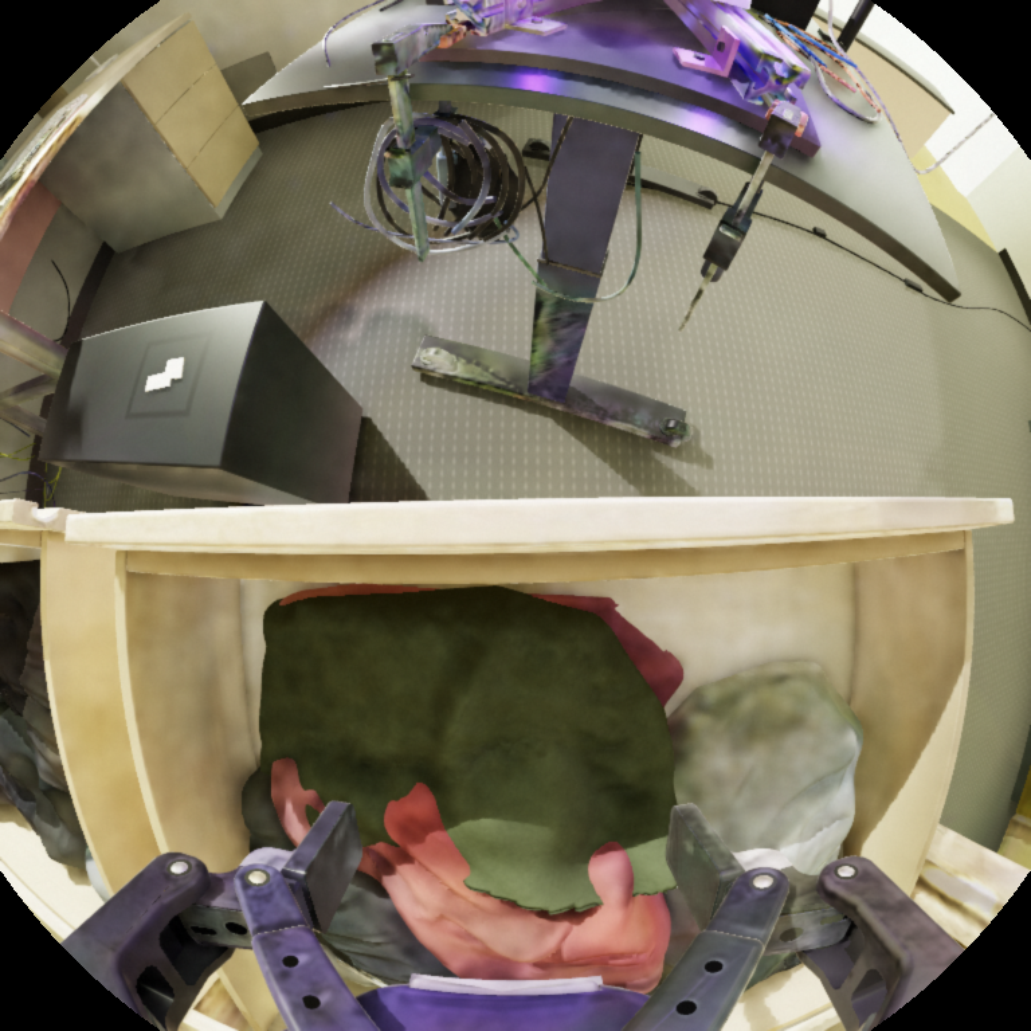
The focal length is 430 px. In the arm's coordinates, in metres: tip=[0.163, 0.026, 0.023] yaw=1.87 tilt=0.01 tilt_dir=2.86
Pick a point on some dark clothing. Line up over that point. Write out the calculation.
Dark clothing: at (482, 718)
Spot straight below the gripper: (511, 718)
Error right in the picture ≈ -0.014 m
Error up in the picture ≈ 0.002 m
Picture right, in the arm's axes = (cos(yaw), sin(yaw)) = (cos(1.87), sin(1.87)) = (-0.295, 0.956)
Picture up, in the arm's axes = (-sin(yaw), cos(yaw)) = (-0.956, -0.295)
Move = error right * picture right + error up * picture up = -0.014 * (-0.295, 0.956) + 0.002 * (-0.956, -0.295) = (0.002, -0.014) m
New position = tip + move = (0.163, 0.026) + (0.002, -0.014) = (0.165, 0.012) m
Distance to move = sqrt(0.002^2 + (-0.014)^2) = 0.014 m
Lined up to begin with (within 0.02 m)? 0.014 < 0.02, so yes
